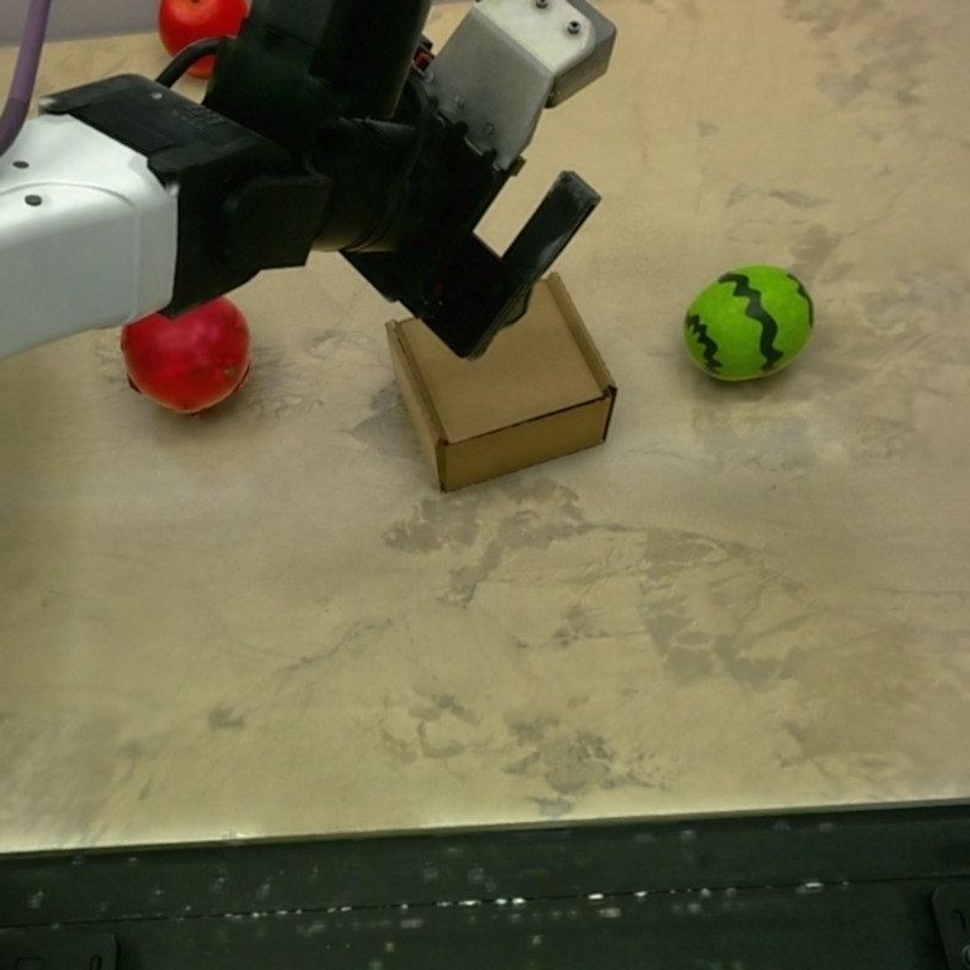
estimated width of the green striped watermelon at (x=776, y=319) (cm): 8.1
